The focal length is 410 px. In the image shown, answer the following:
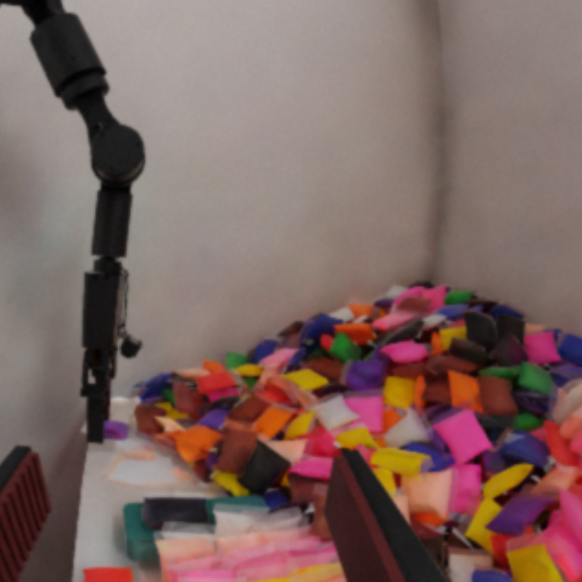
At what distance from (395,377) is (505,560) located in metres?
0.30

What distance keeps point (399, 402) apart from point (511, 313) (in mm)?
271

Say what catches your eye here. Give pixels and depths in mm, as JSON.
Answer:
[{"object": "yellow bag", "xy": [529, 571], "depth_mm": 239}]

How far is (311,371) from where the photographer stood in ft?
1.99

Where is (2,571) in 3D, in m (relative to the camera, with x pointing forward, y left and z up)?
(0.059, 0.061, -0.063)

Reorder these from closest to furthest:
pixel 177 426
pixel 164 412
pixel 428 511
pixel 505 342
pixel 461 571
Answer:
pixel 461 571
pixel 428 511
pixel 505 342
pixel 177 426
pixel 164 412

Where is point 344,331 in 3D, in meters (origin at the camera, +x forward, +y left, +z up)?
(0.652, -0.086, -0.064)

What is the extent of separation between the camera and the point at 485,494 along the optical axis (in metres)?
0.36

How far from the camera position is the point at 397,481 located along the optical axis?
41.2cm

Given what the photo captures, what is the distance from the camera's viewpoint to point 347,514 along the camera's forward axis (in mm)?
90

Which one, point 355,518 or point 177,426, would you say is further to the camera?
point 177,426

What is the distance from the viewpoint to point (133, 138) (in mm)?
400

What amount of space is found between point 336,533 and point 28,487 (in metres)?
0.08

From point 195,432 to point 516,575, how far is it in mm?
443

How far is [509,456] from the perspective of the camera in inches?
15.14

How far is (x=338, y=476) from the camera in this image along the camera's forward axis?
10.0 centimetres

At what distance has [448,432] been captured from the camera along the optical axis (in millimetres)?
418

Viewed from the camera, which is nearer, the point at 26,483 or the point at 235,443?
the point at 26,483
